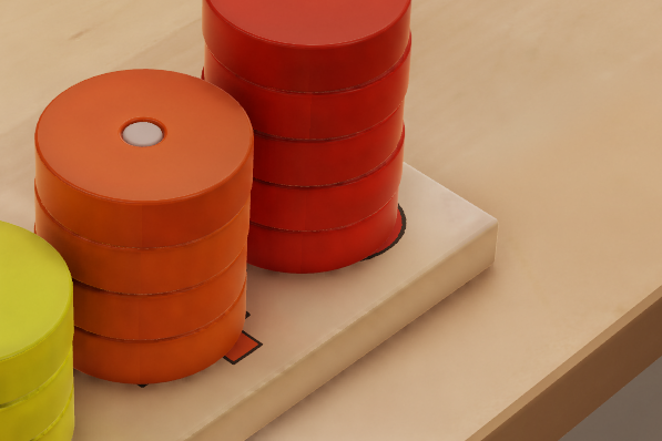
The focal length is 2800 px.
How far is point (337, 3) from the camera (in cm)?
48.9
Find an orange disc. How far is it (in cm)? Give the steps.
Location: (167, 177)
Edge pixels: (35, 158), (252, 158)
Apparent size = 252 − 35 = 217 px
True size ≈ 3.6 cm
Distance = focal length × true size / apparent size = 2800 × 3.6 / 217 = 46.5 cm
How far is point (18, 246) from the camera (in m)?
0.465
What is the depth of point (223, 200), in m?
0.468
